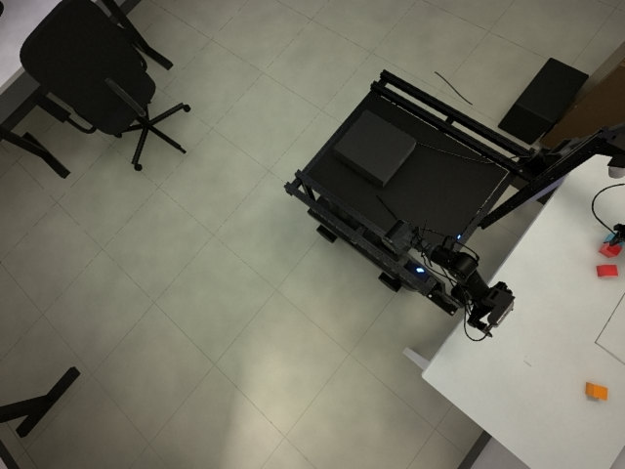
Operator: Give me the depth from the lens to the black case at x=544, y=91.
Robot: 1.86m
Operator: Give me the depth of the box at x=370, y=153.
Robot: 1.31m
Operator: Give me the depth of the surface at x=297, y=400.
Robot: 1.88m
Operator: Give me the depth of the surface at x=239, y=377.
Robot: 1.95m
